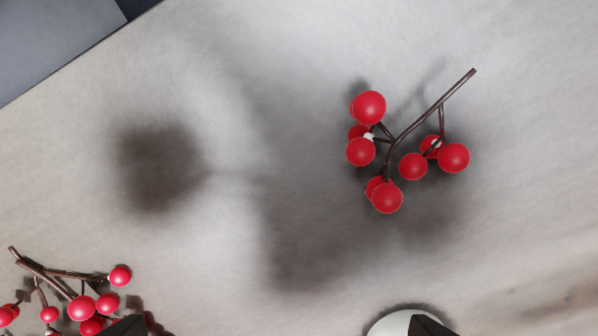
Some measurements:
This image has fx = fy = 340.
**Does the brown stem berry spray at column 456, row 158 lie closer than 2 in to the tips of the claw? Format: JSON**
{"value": false}

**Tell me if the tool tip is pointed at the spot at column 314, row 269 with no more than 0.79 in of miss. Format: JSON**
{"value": false}

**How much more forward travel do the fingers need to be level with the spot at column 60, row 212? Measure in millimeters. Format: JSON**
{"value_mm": 91}

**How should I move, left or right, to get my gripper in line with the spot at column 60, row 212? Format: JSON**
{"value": "left"}

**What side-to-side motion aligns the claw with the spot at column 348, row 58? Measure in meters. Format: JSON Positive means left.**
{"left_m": -0.032}

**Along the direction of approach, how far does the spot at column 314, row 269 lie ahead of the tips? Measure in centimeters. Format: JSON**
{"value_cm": 8.6}

